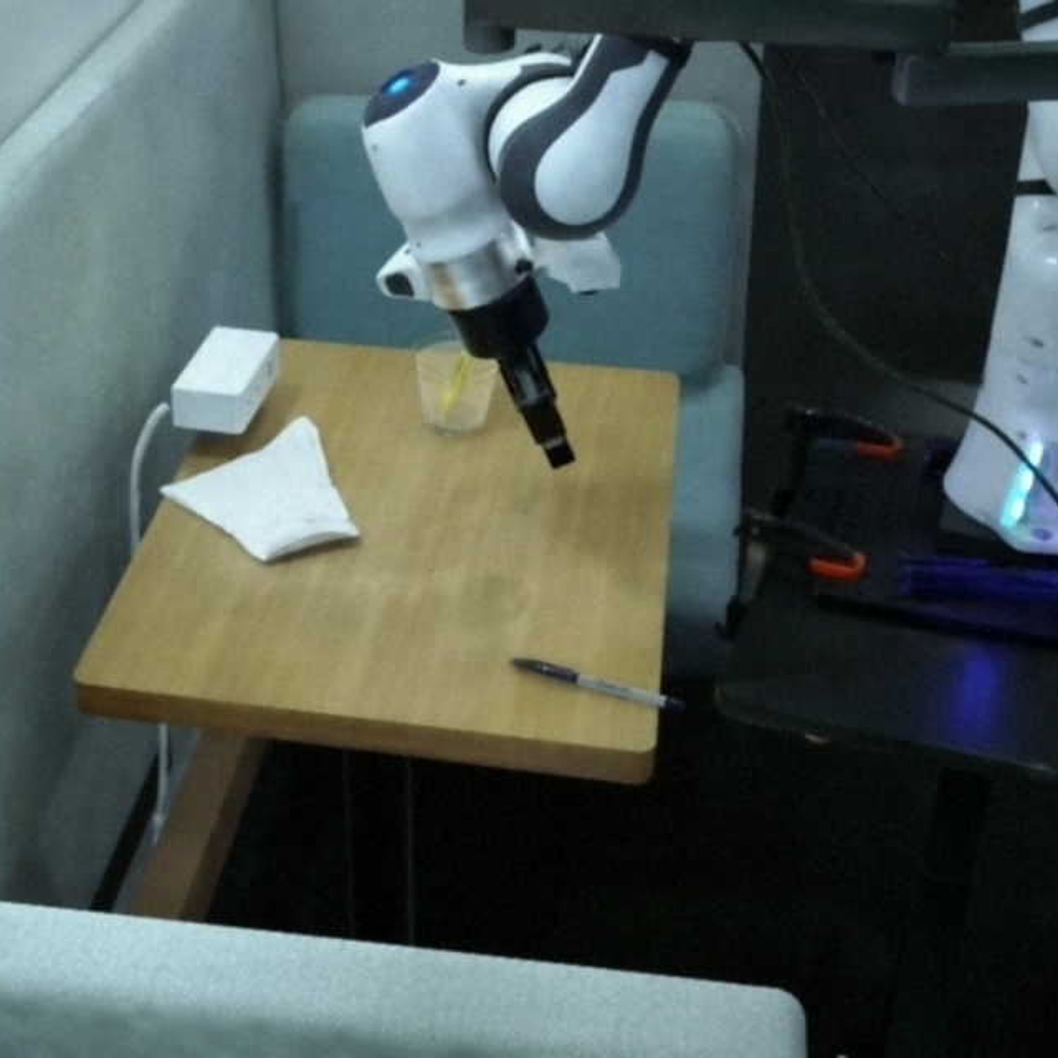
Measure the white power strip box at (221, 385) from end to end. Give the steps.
True size ≈ 12.8 cm
Edge pixels: (191, 435), (256, 330)
Size in pixels = sqrt((256 - 191)^2 + (435 - 330)^2) = 123 px
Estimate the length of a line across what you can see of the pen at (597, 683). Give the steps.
True size ≈ 14.4 cm
Edge pixels: (512, 659), (682, 708)
Size in pixels = sqrt((682 - 512)^2 + (708 - 659)^2) = 177 px
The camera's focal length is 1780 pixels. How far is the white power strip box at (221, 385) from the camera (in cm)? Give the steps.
Distance = focal length * true size / size in pixels = 1780 * 12.8 / 123 = 185.2 cm
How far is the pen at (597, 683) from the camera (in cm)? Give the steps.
Distance = focal length * true size / size in pixels = 1780 * 14.4 / 177 = 144.8 cm
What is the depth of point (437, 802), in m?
2.473
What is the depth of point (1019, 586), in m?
1.437
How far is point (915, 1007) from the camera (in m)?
1.765
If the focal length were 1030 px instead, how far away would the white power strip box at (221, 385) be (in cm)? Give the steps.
Distance = focal length * true size / size in pixels = 1030 * 12.8 / 123 = 107.2 cm
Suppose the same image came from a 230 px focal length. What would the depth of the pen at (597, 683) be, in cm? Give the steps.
Distance = focal length * true size / size in pixels = 230 * 14.4 / 177 = 18.7 cm
